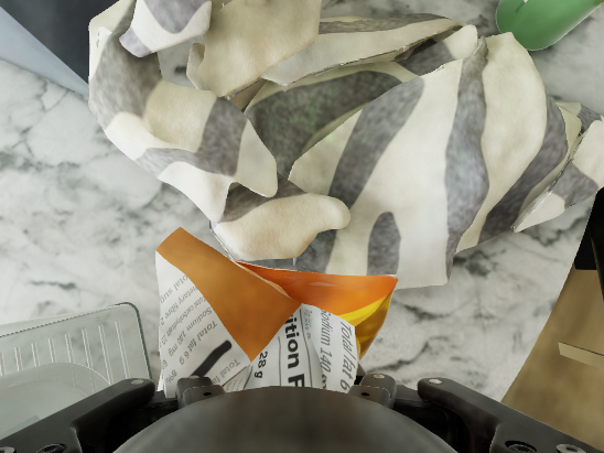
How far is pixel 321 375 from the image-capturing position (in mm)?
137

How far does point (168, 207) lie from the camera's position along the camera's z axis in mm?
229

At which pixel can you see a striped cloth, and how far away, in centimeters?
(476, 118), 18.5 centimeters

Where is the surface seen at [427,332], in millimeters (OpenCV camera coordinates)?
(78, 65, 226)

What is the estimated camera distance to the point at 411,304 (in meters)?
0.228

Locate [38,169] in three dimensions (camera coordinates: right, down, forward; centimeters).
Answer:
(-17.7, -3.9, 22.9)

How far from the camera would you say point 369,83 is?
8.12 inches

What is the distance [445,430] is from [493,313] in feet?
0.436

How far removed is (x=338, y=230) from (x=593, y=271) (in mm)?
1086

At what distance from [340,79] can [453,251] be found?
4.63 inches

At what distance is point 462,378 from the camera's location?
0.224 meters

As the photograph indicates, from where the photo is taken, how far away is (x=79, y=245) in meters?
0.225

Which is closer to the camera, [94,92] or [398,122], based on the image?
[94,92]

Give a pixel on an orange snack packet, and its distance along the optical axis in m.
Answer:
(290,326), 0.151 m

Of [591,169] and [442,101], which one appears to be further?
[591,169]

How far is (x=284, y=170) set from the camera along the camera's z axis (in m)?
0.223

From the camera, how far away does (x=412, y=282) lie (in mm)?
201

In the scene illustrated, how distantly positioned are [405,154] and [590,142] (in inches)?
4.05
